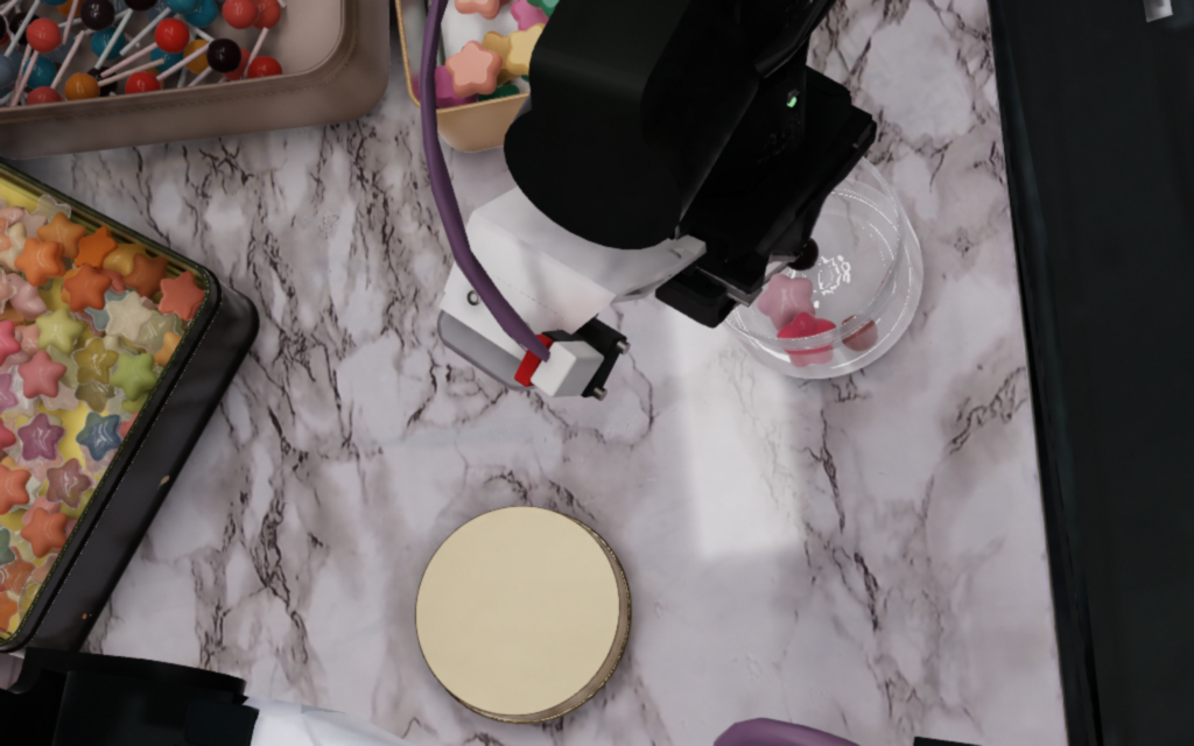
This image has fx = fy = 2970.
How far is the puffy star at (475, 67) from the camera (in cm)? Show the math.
Physical size ~ 2.2 cm
Edges: (447, 71), (502, 64)
Size in the image = sqrt((502 - 447)**2 + (71 - 64)**2) = 55 px
Depth = focal length * physical size / size in the image = 2970 * 2.2 / 55 = 118.8 cm
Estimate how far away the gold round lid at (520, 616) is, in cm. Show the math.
Physical size ~ 8.4 cm
Edges: (446, 691), (601, 536)
Size in the image = sqrt((601 - 446)**2 + (691 - 536)**2) = 219 px
Depth = focal length * physical size / size in the image = 2970 * 8.4 / 219 = 113.9 cm
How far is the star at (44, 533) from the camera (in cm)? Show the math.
Physical size ~ 1.9 cm
Edges: (32, 552), (59, 512)
Size in the image = sqrt((59 - 32)**2 + (552 - 512)**2) = 48 px
Depth = focal length * physical size / size in the image = 2970 * 1.9 / 48 = 117.6 cm
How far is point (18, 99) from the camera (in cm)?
124.3
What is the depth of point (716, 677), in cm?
113.7
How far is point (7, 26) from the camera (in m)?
1.26
